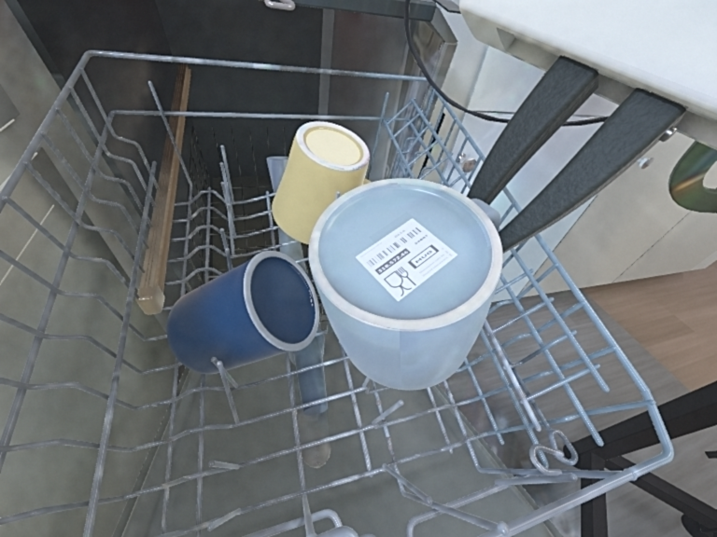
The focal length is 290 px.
Depth reading at the dishwasher rack at x=307, y=404? Tell me briefly.
=> The depth is 10.4 inches.
Identify whichever of the surface at x=53, y=299 and the surface at x=349, y=486 lies farther from the camera. Tell me briefly.
=> The surface at x=349, y=486.
In terms of distance from the camera, by what margin does the surface at x=127, y=193 exceed the surface at x=256, y=324? Tell me briefly.
=> It's 7.2 inches farther away.
